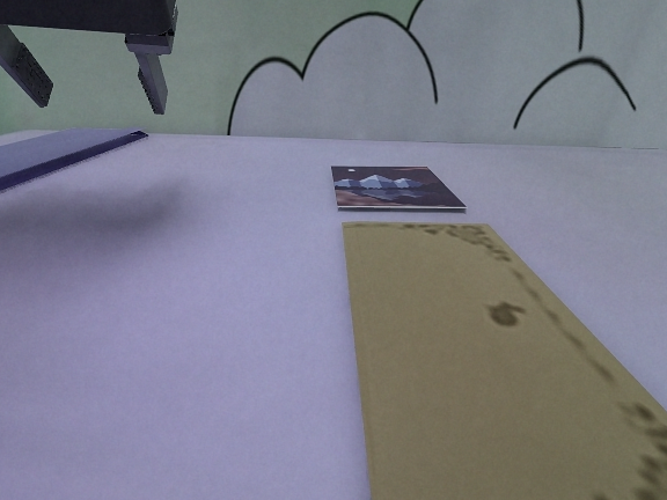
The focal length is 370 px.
In camera coordinates, the surface at (495, 326) has a depth of 15 centimeters.
The camera sees the surface at (410, 336) at a depth of 14 centimeters.
Behind the surface at (572, 374), at a greater camera distance, sits the surface at (162, 97), by 14 centimeters.
Measured from the camera, the surface at (651, 483) is 10 centimeters away.
Straight-line distance, the surface at (495, 326) to the surface at (410, 336): 3 centimeters.
The distance from the camera to the surface at (527, 347) comes out to 14 centimeters.
